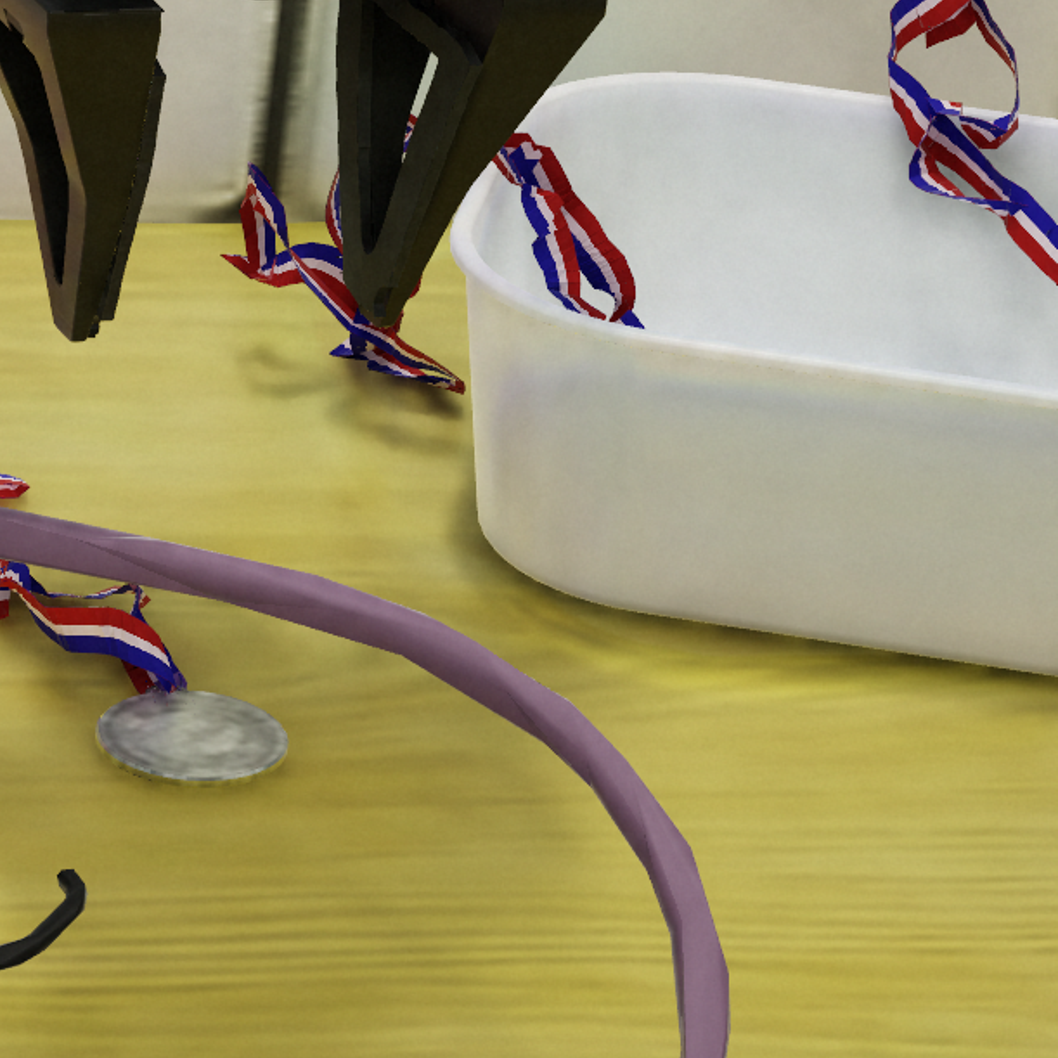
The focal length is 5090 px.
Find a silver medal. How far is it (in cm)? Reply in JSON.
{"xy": [220, 754], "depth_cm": 96.1}
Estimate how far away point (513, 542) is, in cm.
104.4
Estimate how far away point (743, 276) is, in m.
1.150
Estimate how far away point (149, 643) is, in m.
0.985
